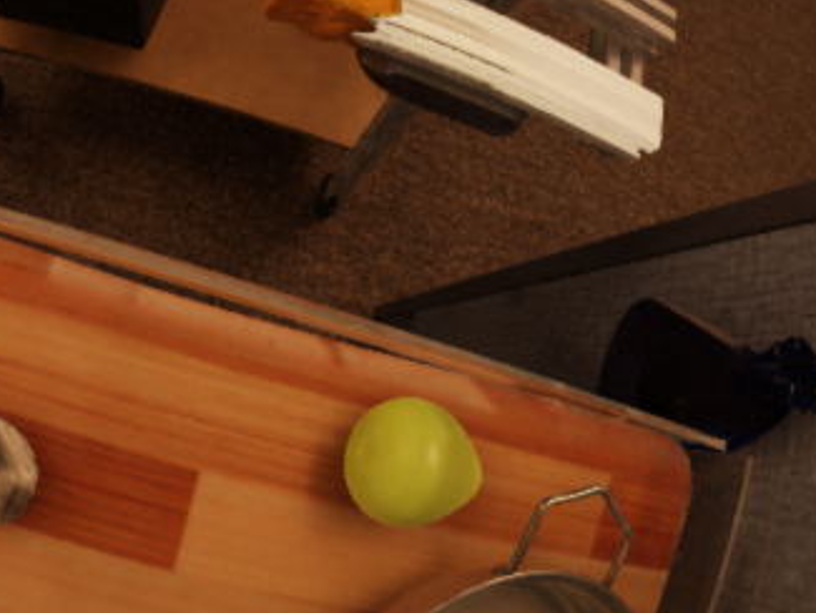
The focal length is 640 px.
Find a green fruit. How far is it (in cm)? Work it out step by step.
Location: (402, 468)
Edges: (349, 491), (466, 433)
Apparent size = √((466 - 349)² + (491 - 433)²) = 131 px
Real size ≈ 3.4 cm
Depth = focal length × real size / apparent size = 640 × 3.4 / 131 = 16.6 cm
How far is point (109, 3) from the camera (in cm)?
44.7
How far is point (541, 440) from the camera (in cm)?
19.6
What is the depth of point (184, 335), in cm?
17.4
